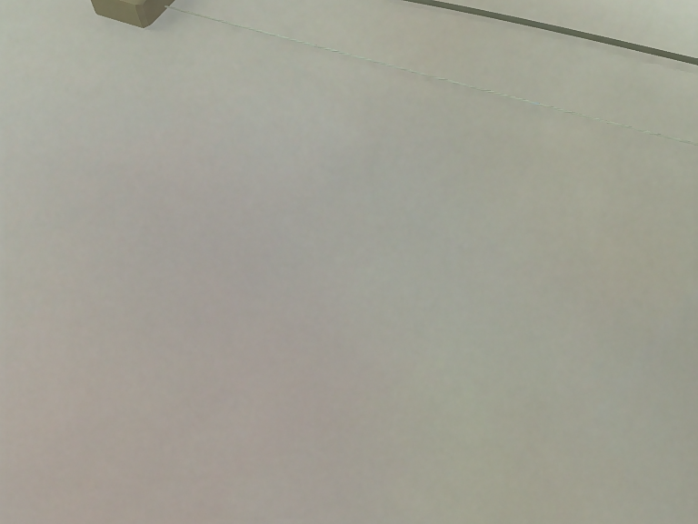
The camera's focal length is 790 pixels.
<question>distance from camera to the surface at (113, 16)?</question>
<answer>816 mm</answer>
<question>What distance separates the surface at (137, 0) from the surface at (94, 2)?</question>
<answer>57 mm</answer>
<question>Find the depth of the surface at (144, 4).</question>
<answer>790 mm</answer>
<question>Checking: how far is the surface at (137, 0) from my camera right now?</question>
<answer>787 mm</answer>
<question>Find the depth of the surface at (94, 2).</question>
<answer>812 mm</answer>
